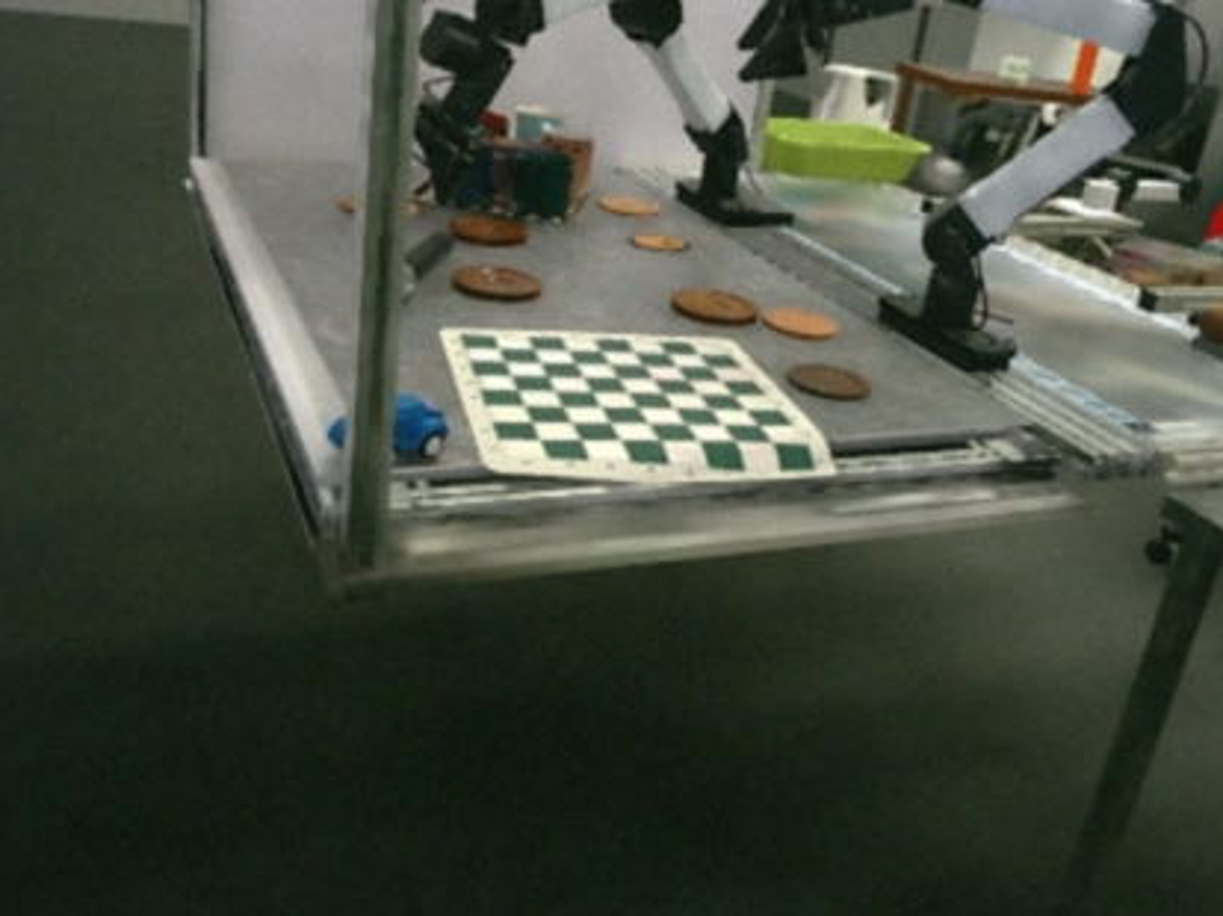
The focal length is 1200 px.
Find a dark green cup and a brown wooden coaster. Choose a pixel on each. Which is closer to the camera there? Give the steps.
Dark green cup: pixel (550, 172), depth ≈ 172.9 cm
Brown wooden coaster: pixel (737, 305), depth ≈ 147.9 cm
Comparison: 147.9 < 172.9
Answer: brown wooden coaster
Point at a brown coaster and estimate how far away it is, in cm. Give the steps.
Location: (802, 373)
Opposite edges: (785, 373), (871, 390)
Size in the image = √((871 − 785)² + (390 − 373)²) = 88 px
Real size ≈ 9.2 cm
Depth = focal length × real size / size in the image = 1200 × 9.2 / 88 = 125.5 cm
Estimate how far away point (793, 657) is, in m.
2.154
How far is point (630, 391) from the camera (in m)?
1.189
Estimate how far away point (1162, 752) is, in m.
2.038
